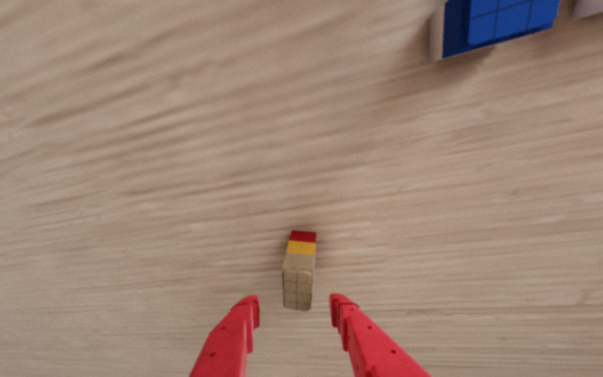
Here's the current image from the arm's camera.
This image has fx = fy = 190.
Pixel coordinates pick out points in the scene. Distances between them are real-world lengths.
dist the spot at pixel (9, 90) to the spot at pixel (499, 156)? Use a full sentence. The distance of the spot at pixel (9, 90) from the spot at pixel (499, 156) is about 0.254 m.
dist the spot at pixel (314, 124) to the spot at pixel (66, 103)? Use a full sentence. The distance of the spot at pixel (314, 124) from the spot at pixel (66, 103) is about 0.134 m.
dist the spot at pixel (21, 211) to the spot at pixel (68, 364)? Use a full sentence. The distance of the spot at pixel (21, 211) from the spot at pixel (68, 364) is about 0.294 m.
